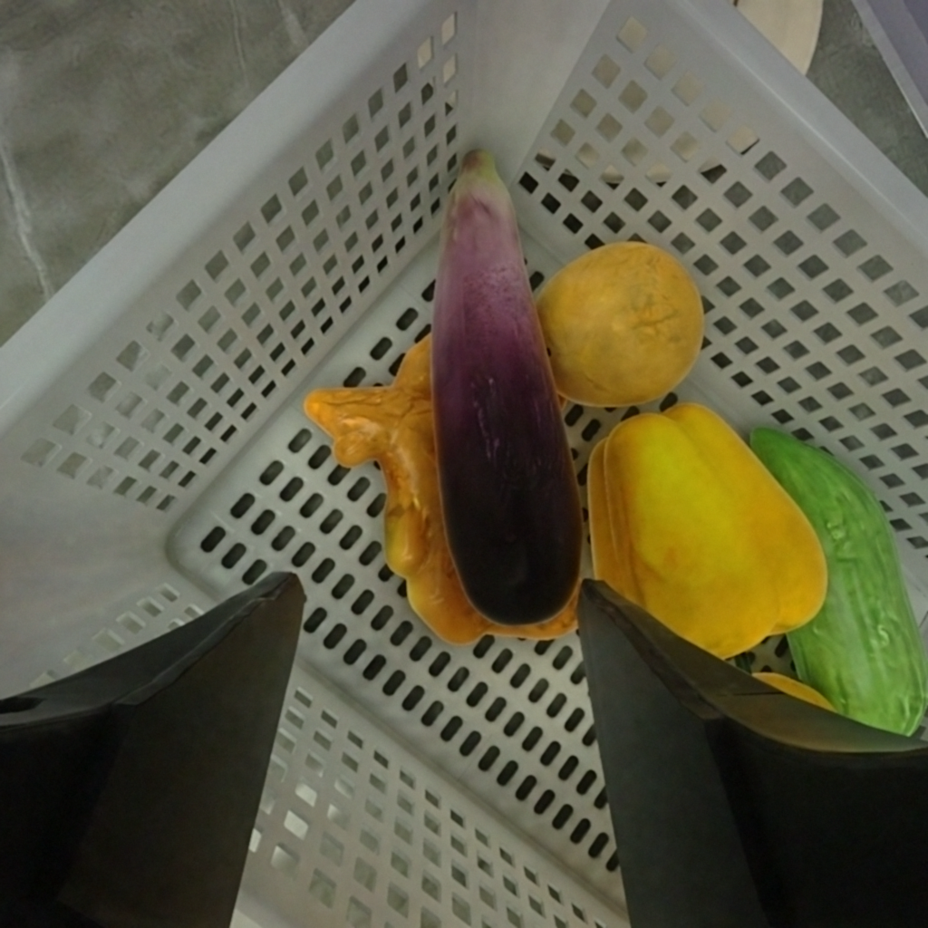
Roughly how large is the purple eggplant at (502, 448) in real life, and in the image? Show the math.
Real size: about 16.2 cm
Edges: (461, 160), (528, 625)
Apparent size = sqrt((528 - 461)^2 + (625 - 160)^2) = 470 px
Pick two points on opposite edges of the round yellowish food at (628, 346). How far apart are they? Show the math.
Real size: about 5.7 cm
Edges: (603, 246), (643, 403)
Apparent size = sqrt((643 - 603)^2 + (403 - 246)^2) = 162 px
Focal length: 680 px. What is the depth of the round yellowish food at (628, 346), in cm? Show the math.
Depth = focal length * real size / apparent size = 680 * 5.7 / 162 = 23.9 cm
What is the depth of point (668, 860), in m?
0.091
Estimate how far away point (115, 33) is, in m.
0.260
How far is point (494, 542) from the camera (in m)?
0.202
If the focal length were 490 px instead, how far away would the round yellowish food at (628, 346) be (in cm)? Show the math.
Depth = focal length * real size / apparent size = 490 * 5.7 / 162 = 17.2 cm
